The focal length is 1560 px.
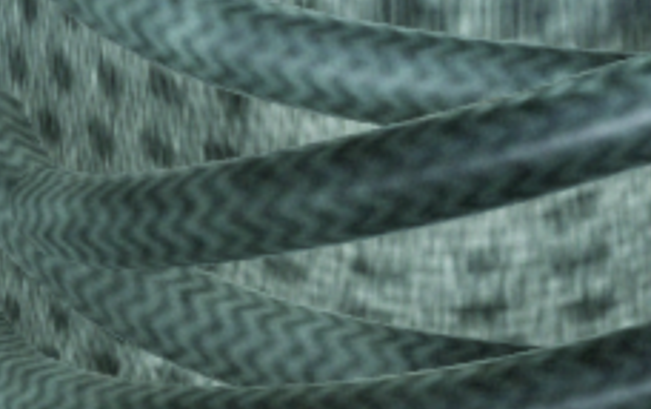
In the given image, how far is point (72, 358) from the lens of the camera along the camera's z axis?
73mm

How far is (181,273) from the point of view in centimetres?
6.5

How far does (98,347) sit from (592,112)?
1.10 inches

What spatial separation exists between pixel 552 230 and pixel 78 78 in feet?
0.08

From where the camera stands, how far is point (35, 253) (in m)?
0.07

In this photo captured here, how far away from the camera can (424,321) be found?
0.07 meters

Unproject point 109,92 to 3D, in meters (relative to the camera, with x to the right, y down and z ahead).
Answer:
(-0.010, -0.005, 0.072)

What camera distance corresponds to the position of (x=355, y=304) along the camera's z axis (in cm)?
6.7

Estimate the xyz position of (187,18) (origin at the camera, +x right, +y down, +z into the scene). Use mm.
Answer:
(-5, -7, 62)

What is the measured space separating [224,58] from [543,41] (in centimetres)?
1.3

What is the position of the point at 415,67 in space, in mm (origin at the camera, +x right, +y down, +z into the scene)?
(3, -5, 59)

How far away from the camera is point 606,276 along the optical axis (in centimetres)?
6.5

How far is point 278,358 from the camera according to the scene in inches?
2.48

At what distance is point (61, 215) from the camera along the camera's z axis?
65 mm

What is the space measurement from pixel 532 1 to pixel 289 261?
0.02 m

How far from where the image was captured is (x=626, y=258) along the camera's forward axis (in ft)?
0.21
